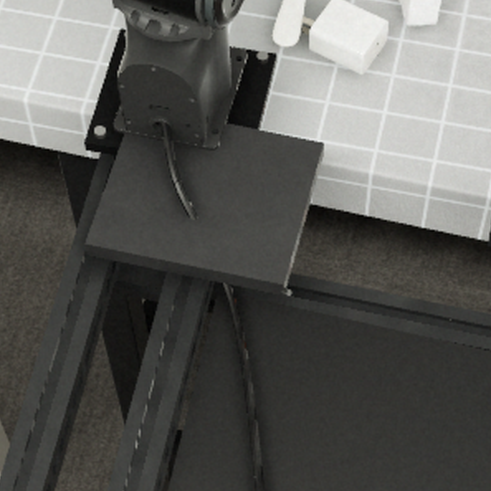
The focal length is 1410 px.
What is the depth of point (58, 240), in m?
1.942
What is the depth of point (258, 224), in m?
1.010
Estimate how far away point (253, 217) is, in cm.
101.3
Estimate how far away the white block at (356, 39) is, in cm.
115.2
